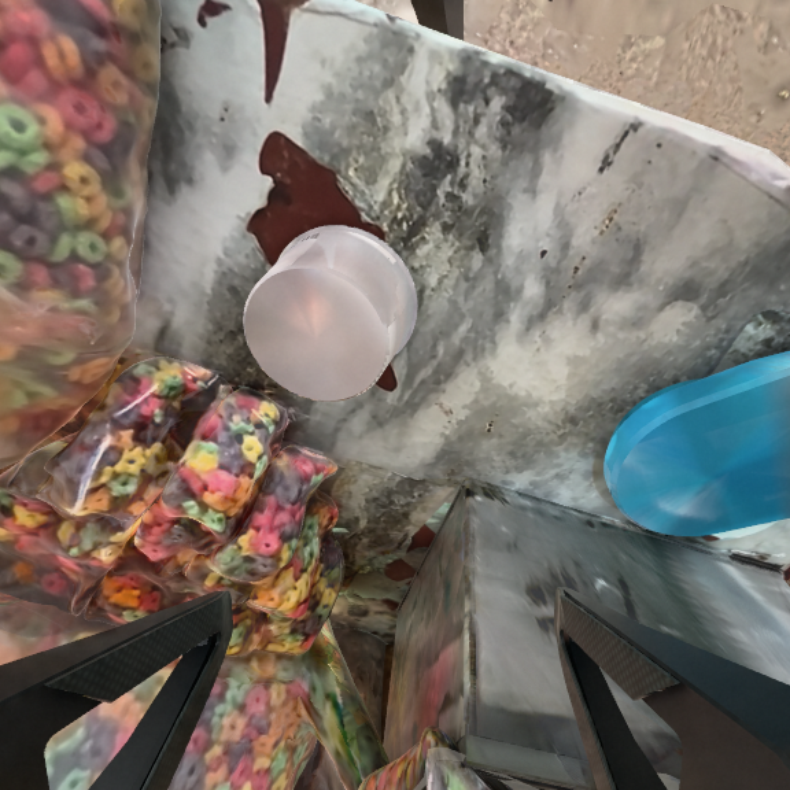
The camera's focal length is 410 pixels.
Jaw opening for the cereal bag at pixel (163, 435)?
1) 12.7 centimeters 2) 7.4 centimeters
2

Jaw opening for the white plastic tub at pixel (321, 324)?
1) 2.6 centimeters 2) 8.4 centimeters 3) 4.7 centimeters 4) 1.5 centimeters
2

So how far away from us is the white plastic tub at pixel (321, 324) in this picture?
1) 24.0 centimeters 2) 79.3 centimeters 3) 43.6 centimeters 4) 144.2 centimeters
1

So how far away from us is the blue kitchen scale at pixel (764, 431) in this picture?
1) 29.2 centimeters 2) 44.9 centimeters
1

